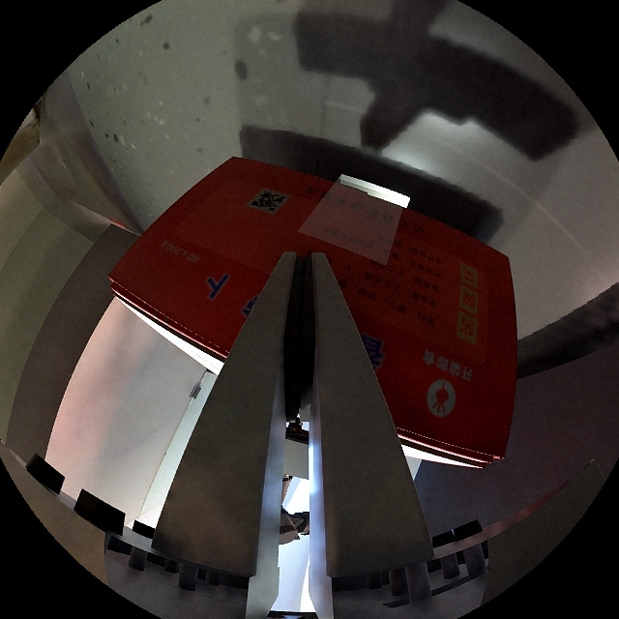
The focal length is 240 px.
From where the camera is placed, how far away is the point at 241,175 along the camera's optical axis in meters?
0.128

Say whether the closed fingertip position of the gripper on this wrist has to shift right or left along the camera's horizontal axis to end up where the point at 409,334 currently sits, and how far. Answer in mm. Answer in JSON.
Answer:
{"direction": "right", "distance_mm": 42}

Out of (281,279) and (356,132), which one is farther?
(356,132)

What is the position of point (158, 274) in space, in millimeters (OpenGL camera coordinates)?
(-70, 16, -93)

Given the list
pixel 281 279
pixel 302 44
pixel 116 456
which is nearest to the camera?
pixel 281 279

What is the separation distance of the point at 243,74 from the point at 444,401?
23.6 centimetres

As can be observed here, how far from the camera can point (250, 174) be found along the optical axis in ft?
0.424

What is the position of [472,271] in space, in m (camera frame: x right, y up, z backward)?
(0.086, 0.020, -0.103)

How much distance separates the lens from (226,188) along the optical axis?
12.2 cm

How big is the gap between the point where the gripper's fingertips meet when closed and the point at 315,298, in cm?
3.4

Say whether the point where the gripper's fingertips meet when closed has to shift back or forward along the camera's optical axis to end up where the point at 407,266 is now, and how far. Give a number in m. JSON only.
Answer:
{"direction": "forward", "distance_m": 0.024}

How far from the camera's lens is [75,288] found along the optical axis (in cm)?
40.9

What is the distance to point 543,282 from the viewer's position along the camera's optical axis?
14.2 cm

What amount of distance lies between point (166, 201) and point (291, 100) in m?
0.280

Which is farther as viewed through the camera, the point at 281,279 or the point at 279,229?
the point at 279,229

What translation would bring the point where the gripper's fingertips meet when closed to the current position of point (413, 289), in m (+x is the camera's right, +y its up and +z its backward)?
(0.048, 0.002, -0.018)

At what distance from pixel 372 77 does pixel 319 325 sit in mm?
157

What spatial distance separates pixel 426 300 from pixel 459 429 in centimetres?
5.6

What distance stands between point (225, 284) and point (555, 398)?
286mm

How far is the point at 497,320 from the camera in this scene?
9.0 cm

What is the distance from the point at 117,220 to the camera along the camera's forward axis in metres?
0.460

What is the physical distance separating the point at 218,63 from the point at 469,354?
9.91 inches

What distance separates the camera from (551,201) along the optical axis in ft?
0.291

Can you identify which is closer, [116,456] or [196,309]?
[196,309]

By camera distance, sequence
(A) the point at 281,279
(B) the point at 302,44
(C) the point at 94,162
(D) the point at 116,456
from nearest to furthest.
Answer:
(A) the point at 281,279, (B) the point at 302,44, (C) the point at 94,162, (D) the point at 116,456

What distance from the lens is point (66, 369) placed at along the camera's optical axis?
1.065ft

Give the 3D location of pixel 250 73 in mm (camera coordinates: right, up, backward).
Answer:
(-43, 173, -108)
